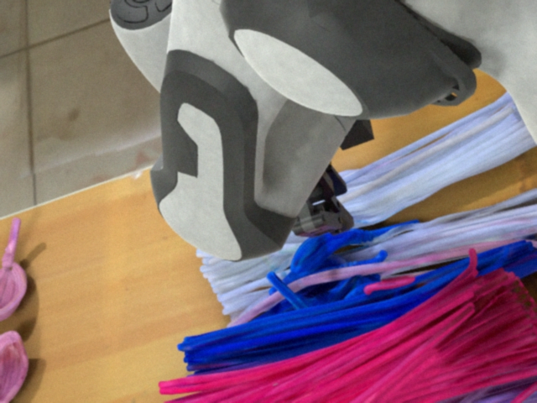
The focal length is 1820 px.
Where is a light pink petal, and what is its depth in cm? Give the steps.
Position in the image: (13, 292)
Edge pixels: (13, 219), (13, 312)
Span in pixels = 312 - 219 = 93 px
Real span ~ 8.8 cm
Distance from the camera = focal length * real span / span in pixels = 1820 * 8.8 / 93 = 172.2 cm
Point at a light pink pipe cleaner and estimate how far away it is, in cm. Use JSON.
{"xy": [450, 253], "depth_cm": 149.0}
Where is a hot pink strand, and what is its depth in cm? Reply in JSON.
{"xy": [404, 349], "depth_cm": 139.3}
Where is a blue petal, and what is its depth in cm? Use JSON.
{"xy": [315, 252], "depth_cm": 151.7}
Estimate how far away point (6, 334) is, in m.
1.62
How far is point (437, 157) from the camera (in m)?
1.53
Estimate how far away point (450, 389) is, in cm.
139.6
